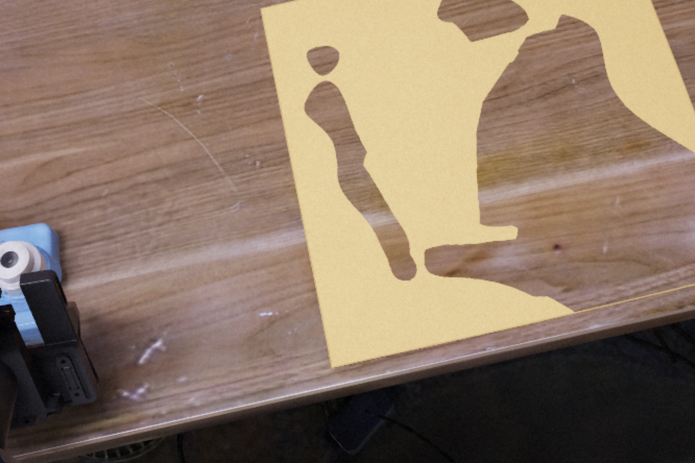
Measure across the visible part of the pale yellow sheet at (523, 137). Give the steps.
True size ≈ 30.2 cm
Endpoints: (296, 188), (690, 100)
Apparent size = √((690 − 296)² + (188 − 100)²) = 404 px
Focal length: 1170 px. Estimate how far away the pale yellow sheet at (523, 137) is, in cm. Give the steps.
Distance from the camera = focal length × true size ÷ apparent size = 1170 × 30.2 ÷ 404 = 87.5 cm
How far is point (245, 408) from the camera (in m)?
0.787
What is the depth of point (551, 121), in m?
0.877
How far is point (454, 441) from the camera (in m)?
1.623
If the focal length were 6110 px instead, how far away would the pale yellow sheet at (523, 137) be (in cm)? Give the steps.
Distance from the camera = focal length × true size ÷ apparent size = 6110 × 30.2 ÷ 404 = 456.7 cm
